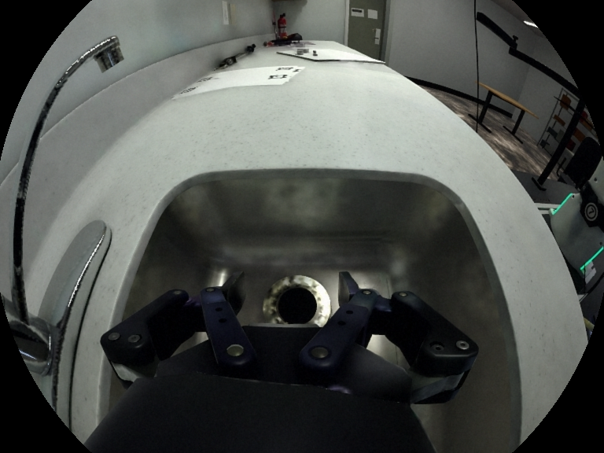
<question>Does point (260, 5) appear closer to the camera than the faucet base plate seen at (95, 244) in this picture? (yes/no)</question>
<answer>no</answer>
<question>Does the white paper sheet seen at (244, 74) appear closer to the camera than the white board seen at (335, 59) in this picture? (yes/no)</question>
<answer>yes</answer>
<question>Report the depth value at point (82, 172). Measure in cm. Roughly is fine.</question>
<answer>19</answer>
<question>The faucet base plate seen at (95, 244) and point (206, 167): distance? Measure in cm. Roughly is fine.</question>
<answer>12</answer>
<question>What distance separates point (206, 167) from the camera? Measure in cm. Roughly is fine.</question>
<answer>18</answer>
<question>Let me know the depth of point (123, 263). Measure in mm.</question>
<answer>116</answer>
